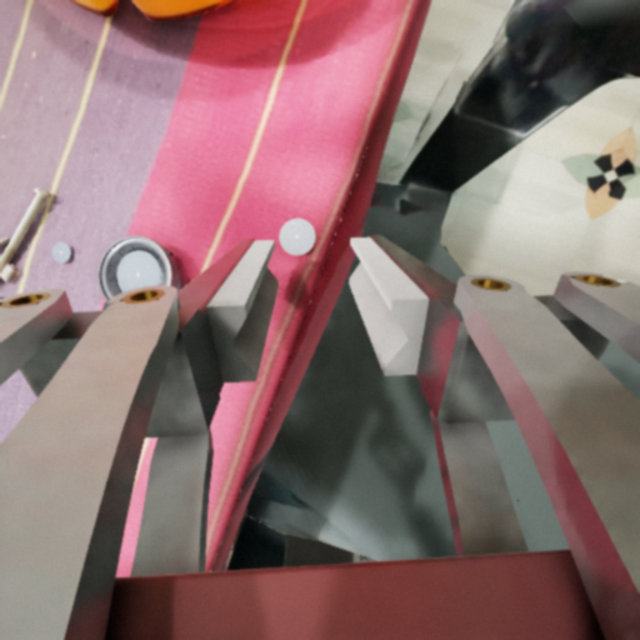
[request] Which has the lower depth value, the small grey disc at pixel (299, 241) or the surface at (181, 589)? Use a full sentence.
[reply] Comparing the small grey disc at pixel (299, 241) and the surface at (181, 589), the smaller distance from the camera belongs to the surface at (181, 589).
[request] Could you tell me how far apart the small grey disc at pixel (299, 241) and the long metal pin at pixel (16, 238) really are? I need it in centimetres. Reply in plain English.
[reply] Straight-line distance, the small grey disc at pixel (299, 241) to the long metal pin at pixel (16, 238): 14.1 cm.
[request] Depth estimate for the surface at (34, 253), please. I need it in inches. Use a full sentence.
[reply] Relative to the camera, the surface at (34, 253) sits at a depth of 5.7 in.
